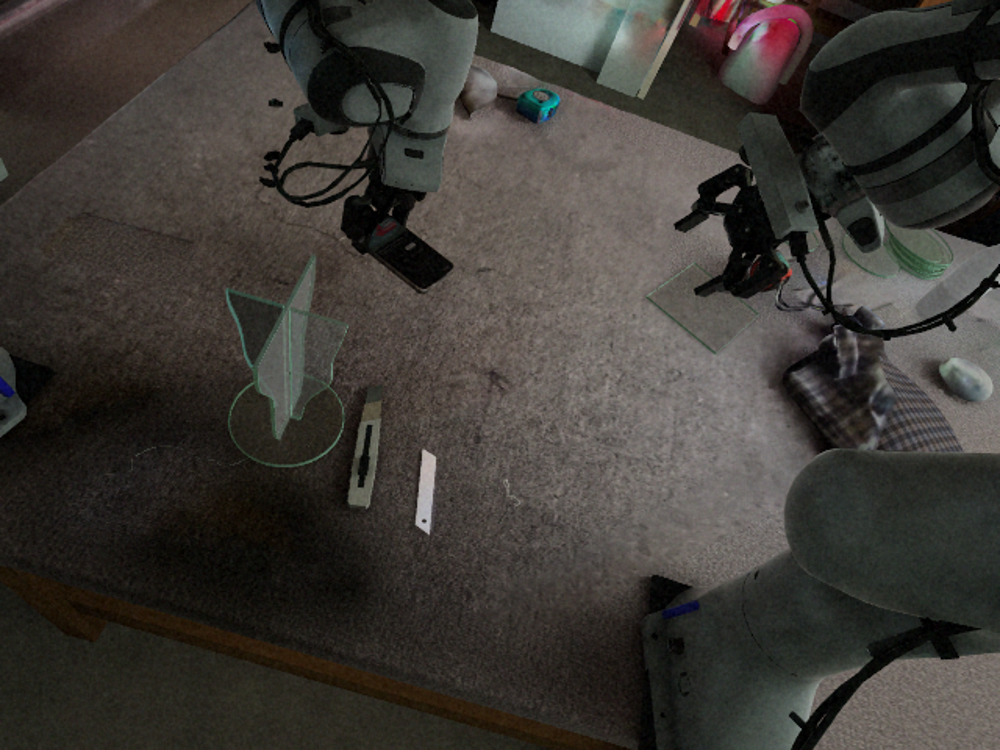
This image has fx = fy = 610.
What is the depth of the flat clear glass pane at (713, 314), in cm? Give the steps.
Physical size: about 14.6 cm
Endpoints: (670, 279), (737, 334)
Apparent size = sqrt((737 - 670)^2 + (334 - 279)^2) = 87 px
Distance from the camera = focal length * physical size / apparent size = 610 * 14.6 / 87 = 102.4 cm
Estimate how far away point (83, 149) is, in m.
0.902
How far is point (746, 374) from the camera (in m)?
0.992
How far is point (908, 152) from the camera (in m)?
0.478
